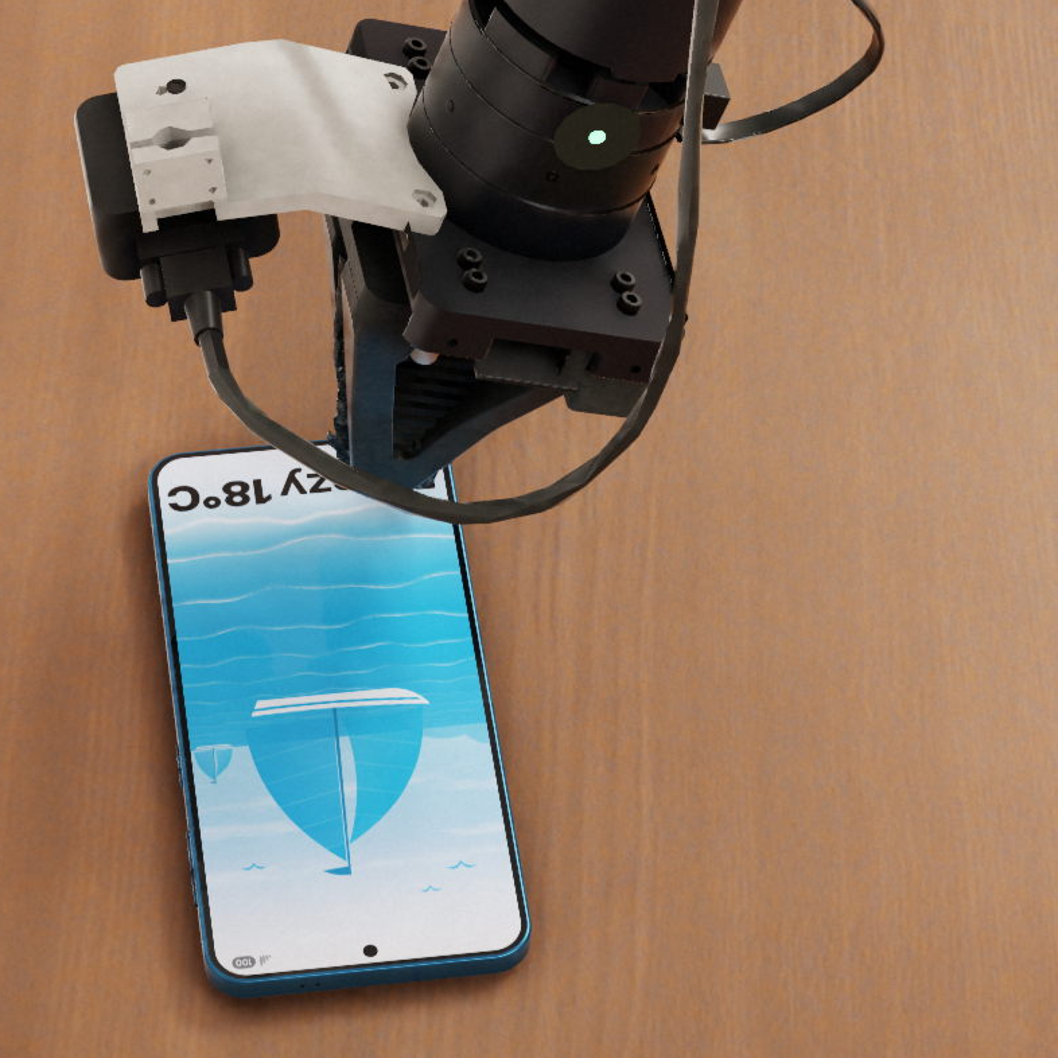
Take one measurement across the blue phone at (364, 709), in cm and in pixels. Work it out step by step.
Actual size ≈ 7.6 cm
Endpoints: (176, 732), (491, 694)
Apparent size = √((491 - 176)² + (732 - 694)²) = 317 px
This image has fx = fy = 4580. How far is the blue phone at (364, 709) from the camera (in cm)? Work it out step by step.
Distance = focal length · actual size / apparent size = 4580 · 7.6 / 317 = 109.8 cm
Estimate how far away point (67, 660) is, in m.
1.118
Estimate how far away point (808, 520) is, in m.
1.141
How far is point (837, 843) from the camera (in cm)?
108.0
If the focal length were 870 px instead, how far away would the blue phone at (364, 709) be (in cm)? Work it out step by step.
Distance = focal length · actual size / apparent size = 870 · 7.6 / 317 = 20.9 cm
